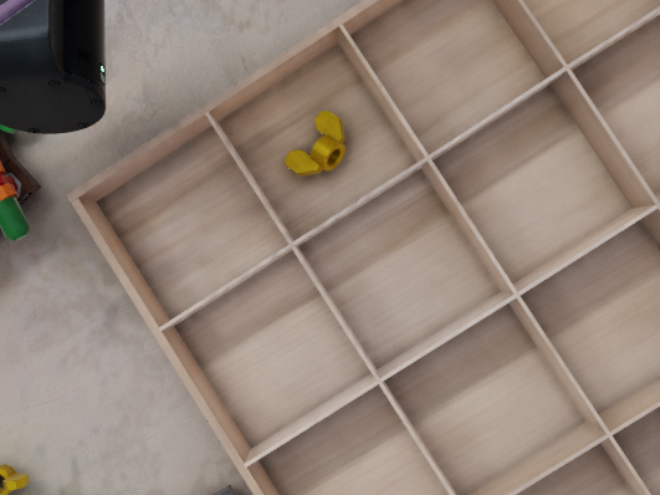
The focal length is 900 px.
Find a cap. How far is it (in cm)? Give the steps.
Pixel: (14, 223)
Edge pixels: (1, 200), (21, 238)
Size in the image = sqrt((21 - 1)**2 + (238 - 200)**2) = 43 px
Actual size ~ 3.0 cm
Depth = focal length * actual size / size in the image = 900 * 3.0 / 43 = 62.8 cm
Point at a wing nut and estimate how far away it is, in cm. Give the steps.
Pixel: (326, 157)
Edge pixels: (300, 176), (341, 121)
Size in the image = sqrt((341 - 300)**2 + (176 - 121)**2) = 69 px
Actual size ~ 4.9 cm
Depth = focal length * actual size / size in the image = 900 * 4.9 / 69 = 63.9 cm
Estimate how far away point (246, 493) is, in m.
0.66
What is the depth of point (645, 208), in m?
0.60
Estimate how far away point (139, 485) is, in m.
0.67
